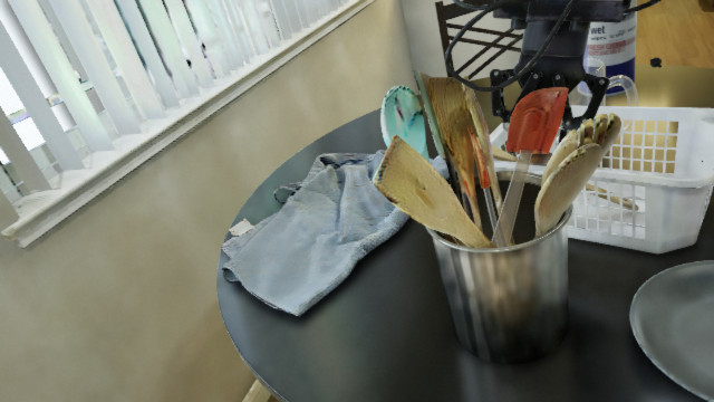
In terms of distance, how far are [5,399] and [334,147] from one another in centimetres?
77.8

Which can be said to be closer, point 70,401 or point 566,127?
point 566,127

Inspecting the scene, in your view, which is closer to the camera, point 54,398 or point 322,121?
point 54,398

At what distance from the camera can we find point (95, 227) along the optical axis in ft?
3.373

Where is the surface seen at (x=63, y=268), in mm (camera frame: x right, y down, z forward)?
(-569, 131, 967)

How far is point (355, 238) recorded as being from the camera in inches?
30.36

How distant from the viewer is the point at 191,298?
1.269m

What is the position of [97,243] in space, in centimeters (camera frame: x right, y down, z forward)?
(-53.6, 8.9, 103.3)

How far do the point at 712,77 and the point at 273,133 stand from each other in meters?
1.134

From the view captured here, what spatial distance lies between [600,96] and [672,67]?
637 millimetres

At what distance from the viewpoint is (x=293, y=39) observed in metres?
1.690

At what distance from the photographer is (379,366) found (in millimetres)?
567

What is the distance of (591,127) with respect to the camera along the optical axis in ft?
1.185

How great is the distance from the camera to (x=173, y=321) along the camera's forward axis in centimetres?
121.6

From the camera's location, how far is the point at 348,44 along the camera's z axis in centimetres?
204.1

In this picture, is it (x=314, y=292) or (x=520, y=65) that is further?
(x=314, y=292)

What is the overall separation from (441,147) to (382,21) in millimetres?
1985
